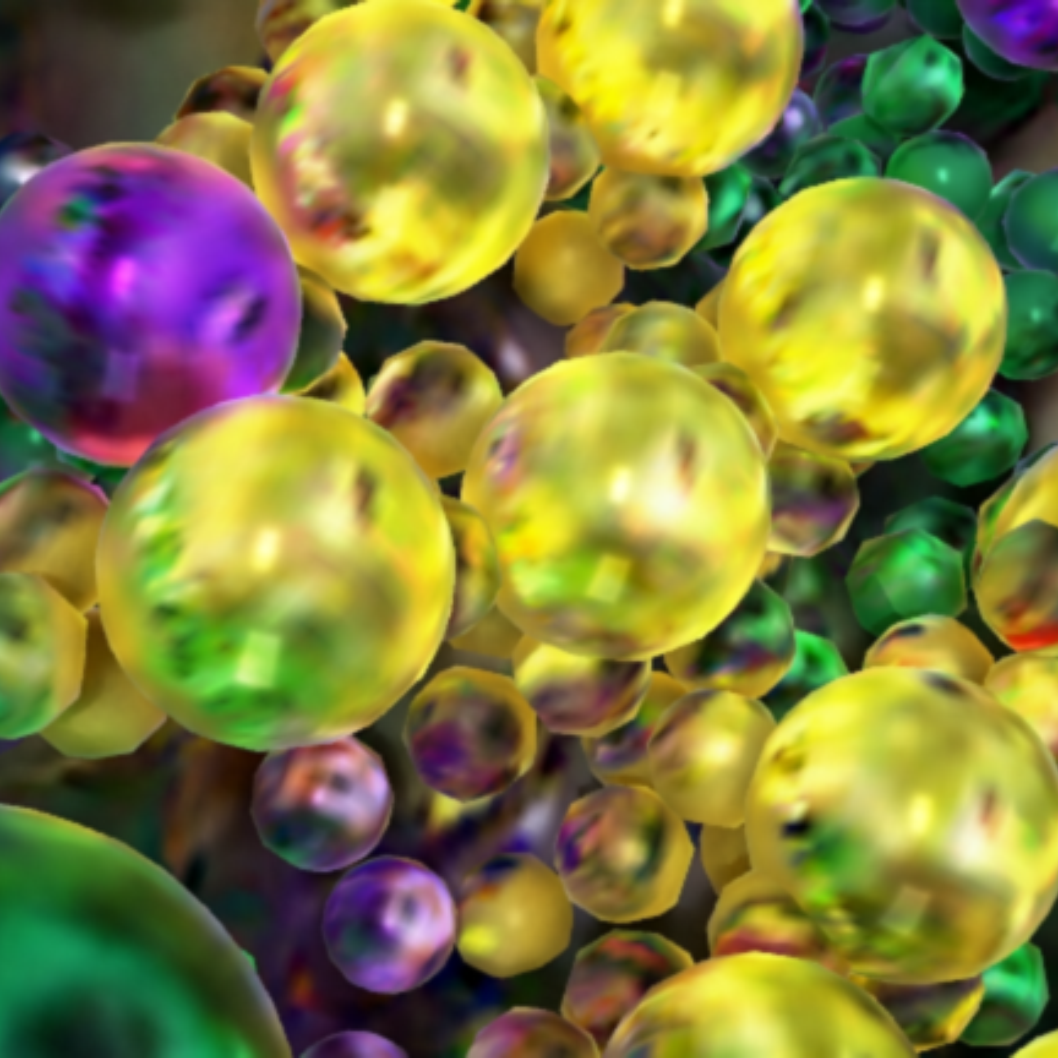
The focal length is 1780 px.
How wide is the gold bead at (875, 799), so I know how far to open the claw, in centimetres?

Just about 2.9 centimeters.

